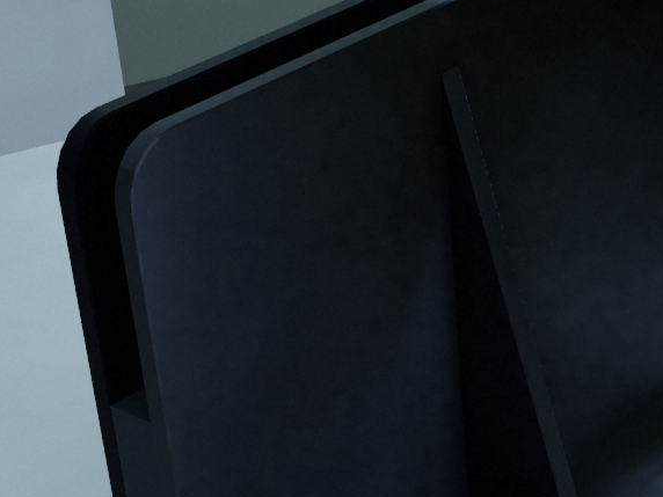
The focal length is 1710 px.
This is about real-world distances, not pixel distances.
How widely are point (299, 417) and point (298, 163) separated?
4.8 centimetres

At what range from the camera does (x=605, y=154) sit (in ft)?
1.208

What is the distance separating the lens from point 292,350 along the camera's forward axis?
30.5cm

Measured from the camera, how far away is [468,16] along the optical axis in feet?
1.056

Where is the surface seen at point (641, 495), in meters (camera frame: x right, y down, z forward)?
(0.068, 0.054, 0.375)

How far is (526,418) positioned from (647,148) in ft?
0.250

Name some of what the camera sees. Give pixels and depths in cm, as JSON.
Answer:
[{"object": "black knife stand", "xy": [456, 384], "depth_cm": 34.6}]

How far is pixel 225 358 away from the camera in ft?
0.959

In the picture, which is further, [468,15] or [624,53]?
[624,53]

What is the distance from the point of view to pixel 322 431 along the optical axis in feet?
1.040

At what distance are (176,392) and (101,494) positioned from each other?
128 millimetres

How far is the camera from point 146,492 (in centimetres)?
29.8

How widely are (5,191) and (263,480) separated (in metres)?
0.303

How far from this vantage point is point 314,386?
12.29 inches

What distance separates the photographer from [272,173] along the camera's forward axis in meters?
0.291

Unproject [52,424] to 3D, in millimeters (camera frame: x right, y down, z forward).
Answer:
(-72, 46, 438)
